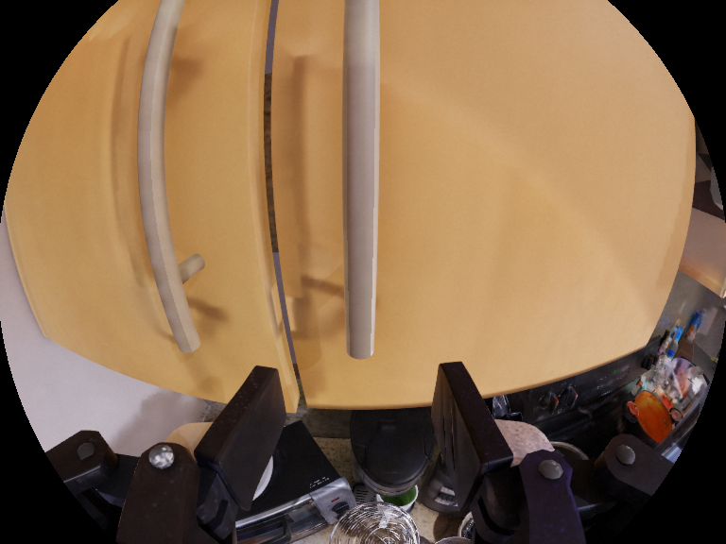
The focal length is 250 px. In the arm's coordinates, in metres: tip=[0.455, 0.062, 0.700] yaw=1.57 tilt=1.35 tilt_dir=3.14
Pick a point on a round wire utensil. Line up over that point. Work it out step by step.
Round wire utensil: pixel (412, 522)
Going straight down, the gripper lands: below the picture
Error right in the picture: about 0.082 m
Error up in the picture: about 0.023 m
Picture right, in the arm's axes = (cos(yaw), sin(yaw)) = (cos(1.57), sin(1.57)) = (0.001, 1.000)
Picture up, in the arm's axes = (-sin(yaw), cos(yaw)) = (-1.000, 0.001)
Move = error right * picture right + error up * picture up = 0.082 * (0.001, 1.000) + 0.023 * (-1.000, 0.001) = (-0.023, 0.082) m
Goal = tip + move = (0.455, 0.062) + (-0.023, 0.082) = (0.432, 0.144) m
Length of the move = sqrt((-0.023)^2 + 0.082^2) = 0.085 m
Already lined up (within 0.02 m)? 0.085 >= 0.02, so no
